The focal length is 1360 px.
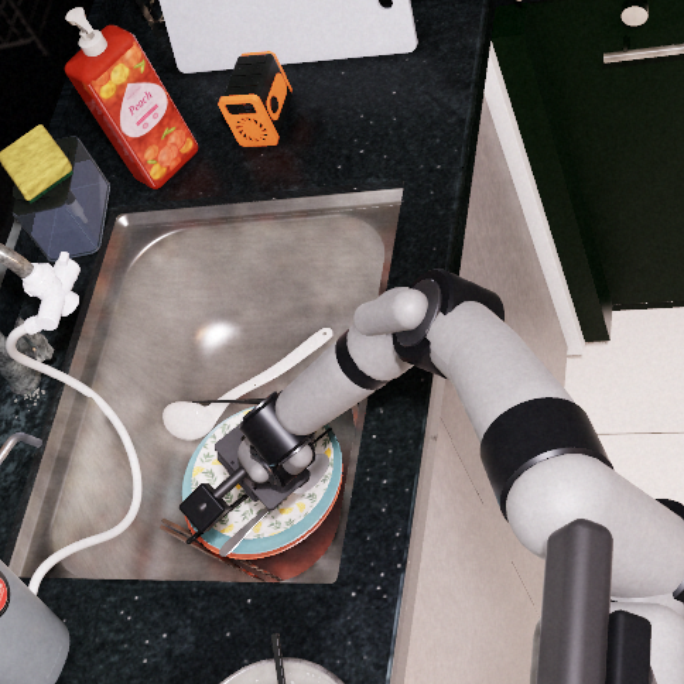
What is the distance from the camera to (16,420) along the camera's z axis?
1.693 meters

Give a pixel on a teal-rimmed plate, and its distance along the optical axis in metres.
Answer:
(297, 530), 1.726 metres

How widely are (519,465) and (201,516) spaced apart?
2.059 feet

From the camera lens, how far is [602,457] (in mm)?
983

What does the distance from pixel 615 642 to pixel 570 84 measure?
1334mm

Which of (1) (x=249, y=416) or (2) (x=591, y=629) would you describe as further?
(1) (x=249, y=416)

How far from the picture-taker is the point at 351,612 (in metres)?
1.396

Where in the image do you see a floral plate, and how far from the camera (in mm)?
(301, 503), 1743 mm

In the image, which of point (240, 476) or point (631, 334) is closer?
point (240, 476)

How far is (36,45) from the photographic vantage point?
190.0 cm

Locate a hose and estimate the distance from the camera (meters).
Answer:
(77, 546), 1.597 meters

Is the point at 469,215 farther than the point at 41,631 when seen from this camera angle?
Yes

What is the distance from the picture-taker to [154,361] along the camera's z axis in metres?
1.872

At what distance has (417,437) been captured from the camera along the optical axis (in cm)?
149.2

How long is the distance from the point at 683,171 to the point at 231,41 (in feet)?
2.468

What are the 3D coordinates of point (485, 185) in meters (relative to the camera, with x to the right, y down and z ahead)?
(0.200, -0.218, 1.903)

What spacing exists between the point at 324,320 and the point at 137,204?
30.8 centimetres

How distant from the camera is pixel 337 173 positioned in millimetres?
1760

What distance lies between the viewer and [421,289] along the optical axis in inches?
47.04

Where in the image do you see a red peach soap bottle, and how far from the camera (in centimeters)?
(168, 146), 182.2 centimeters

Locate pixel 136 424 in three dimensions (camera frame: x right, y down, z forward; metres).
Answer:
(-0.276, 0.111, 1.815)

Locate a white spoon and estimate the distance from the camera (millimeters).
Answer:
(198, 419), 1896 millimeters
